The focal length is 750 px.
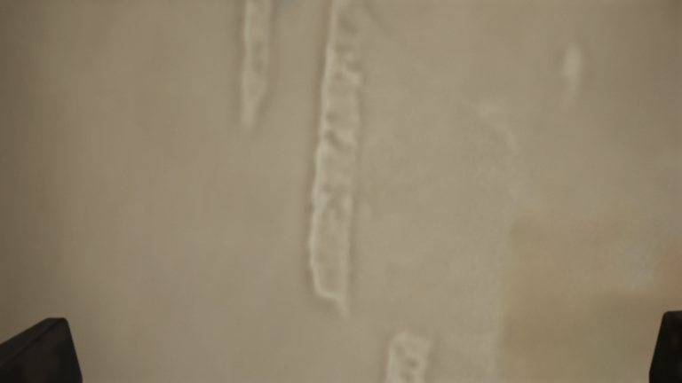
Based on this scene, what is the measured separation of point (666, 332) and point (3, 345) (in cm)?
9.3

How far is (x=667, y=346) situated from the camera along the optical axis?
0.111 m

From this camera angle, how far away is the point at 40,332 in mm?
106

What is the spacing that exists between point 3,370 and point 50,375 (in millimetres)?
14

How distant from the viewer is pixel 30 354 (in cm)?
10.1

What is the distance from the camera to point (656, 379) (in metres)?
0.115

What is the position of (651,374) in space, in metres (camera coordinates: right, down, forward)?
(0.048, 0.028, 0.117)

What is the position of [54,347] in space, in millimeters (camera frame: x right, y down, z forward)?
(-41, 22, 109)

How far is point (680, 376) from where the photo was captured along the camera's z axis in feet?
0.350

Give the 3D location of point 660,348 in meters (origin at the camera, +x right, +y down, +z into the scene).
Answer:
(0.048, 0.024, 0.113)

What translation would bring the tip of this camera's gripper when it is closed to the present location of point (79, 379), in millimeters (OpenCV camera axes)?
(-45, 6, 2)

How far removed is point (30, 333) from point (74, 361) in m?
0.013

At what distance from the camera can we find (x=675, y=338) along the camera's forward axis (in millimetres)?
108

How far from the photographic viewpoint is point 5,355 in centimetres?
9.7

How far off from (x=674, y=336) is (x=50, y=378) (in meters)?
0.089

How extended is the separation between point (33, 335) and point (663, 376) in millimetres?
91

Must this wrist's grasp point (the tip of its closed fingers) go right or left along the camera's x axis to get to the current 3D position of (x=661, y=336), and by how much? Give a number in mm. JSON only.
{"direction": "right", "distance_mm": 45}

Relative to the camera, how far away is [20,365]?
98 millimetres

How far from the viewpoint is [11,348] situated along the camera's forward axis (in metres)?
0.099

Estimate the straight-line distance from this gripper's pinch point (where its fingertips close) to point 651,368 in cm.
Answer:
4.5

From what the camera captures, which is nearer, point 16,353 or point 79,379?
point 16,353
